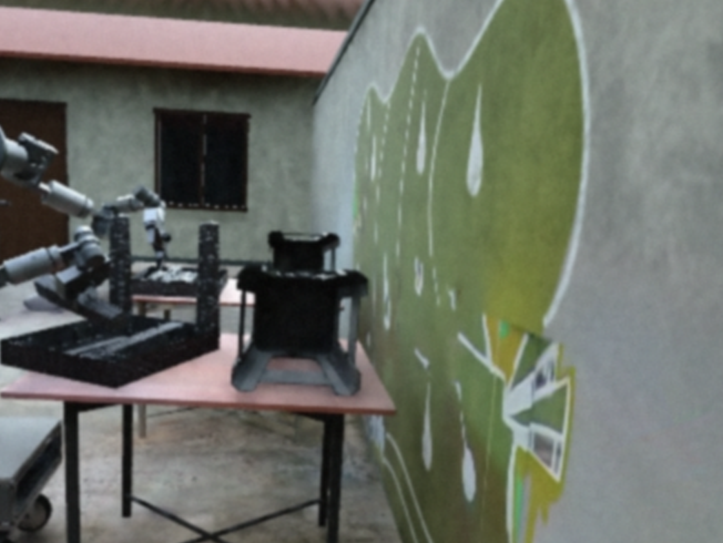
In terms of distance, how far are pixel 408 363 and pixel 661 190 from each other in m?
1.592

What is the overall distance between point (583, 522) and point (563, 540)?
0.090 m

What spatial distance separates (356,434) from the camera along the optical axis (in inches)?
139.03

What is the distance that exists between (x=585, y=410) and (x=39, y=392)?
54.46 inches

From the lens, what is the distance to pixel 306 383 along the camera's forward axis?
190.3 centimetres

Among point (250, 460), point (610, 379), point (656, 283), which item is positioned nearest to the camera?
point (656, 283)

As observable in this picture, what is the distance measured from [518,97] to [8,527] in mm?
1860

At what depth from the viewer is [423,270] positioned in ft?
7.262

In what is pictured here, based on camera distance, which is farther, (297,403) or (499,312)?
(297,403)

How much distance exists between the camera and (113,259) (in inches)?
91.32

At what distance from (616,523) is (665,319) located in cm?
32.4

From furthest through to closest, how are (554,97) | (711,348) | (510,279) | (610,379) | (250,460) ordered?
(250,460), (510,279), (554,97), (610,379), (711,348)

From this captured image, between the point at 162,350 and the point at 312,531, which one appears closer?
the point at 162,350

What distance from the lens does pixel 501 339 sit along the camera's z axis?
1462 millimetres

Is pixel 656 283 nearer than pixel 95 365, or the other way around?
pixel 656 283

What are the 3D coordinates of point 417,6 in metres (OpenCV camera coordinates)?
(0.199, -0.958, 2.484)

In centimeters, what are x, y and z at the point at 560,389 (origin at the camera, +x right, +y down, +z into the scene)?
(35.0, 21.1, 116.7)

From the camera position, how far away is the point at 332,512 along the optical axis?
1891 millimetres

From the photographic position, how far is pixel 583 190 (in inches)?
43.76

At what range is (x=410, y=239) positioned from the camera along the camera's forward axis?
2.423 meters

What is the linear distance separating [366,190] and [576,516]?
2.604 metres

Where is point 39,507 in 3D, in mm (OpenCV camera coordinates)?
(-1189, 870, 2270)

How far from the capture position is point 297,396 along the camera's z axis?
1817mm
